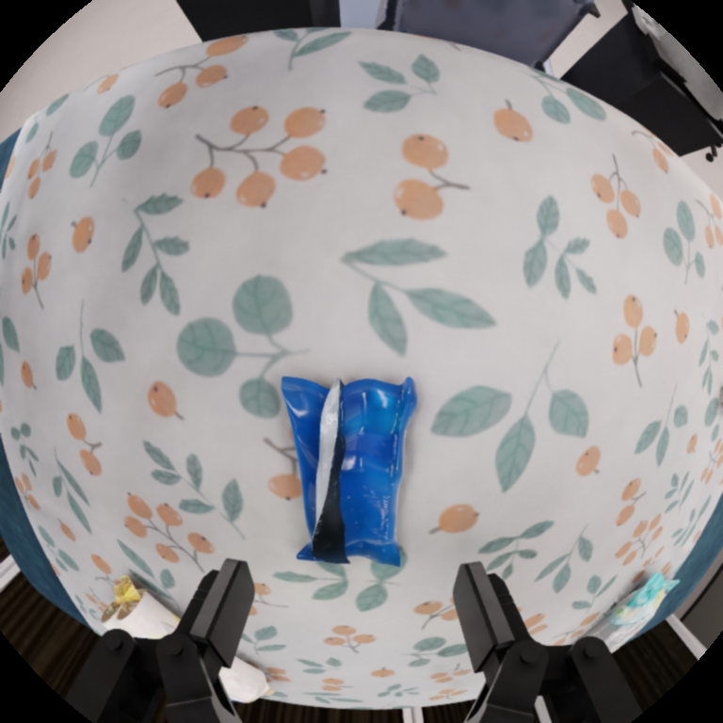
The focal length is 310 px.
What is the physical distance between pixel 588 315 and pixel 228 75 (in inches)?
10.14

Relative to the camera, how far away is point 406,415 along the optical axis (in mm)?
135

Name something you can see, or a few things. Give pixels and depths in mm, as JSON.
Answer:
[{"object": "blue snack packet", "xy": [337, 504], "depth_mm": 135}]

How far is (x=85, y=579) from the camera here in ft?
0.630

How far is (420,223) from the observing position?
0.137m

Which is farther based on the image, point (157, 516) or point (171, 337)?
point (157, 516)

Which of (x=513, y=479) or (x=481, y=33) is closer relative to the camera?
(x=513, y=479)

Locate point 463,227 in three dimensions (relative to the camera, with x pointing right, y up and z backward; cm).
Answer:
(5.0, 6.6, -13.7)

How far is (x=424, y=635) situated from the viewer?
19.4 centimetres

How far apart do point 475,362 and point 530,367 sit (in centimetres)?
3.3

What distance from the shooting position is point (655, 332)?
0.484 ft

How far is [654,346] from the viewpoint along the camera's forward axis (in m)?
0.149

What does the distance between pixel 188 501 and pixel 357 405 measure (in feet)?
0.436

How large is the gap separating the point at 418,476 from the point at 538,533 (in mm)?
112

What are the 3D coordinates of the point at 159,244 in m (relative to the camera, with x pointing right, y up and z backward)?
(-0.110, 0.064, -0.136)

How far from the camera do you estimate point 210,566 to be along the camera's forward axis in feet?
0.576

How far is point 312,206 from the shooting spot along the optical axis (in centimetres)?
13.5

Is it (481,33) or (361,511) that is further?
(481,33)
